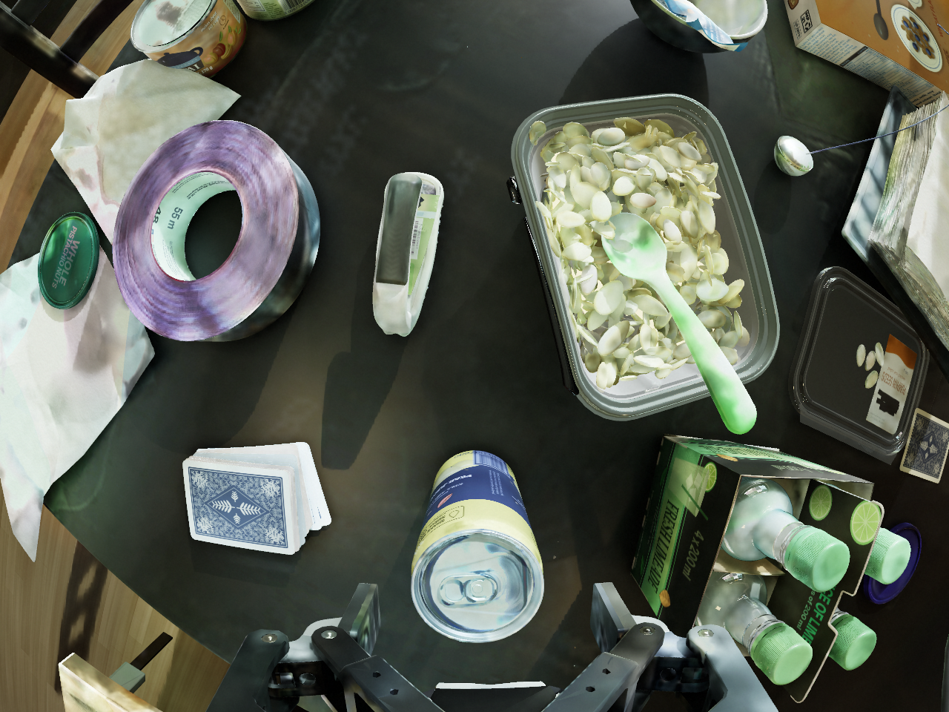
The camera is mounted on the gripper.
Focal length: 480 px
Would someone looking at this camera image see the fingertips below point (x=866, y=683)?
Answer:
No.
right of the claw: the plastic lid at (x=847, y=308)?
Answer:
Yes.
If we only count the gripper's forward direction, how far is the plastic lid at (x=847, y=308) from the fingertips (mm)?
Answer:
Roughly 136 millimetres.
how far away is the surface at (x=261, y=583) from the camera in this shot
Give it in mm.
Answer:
Roughly 325 millimetres.
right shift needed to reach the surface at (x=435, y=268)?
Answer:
No.
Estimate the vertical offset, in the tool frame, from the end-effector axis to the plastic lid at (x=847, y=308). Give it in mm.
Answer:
Up by 137 millimetres.
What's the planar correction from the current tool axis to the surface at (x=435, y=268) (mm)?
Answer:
Left by 31 millimetres / up by 156 millimetres.
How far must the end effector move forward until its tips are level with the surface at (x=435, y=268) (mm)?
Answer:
Roughly 139 millimetres.
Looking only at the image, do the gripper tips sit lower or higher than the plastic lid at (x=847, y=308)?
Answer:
Lower.
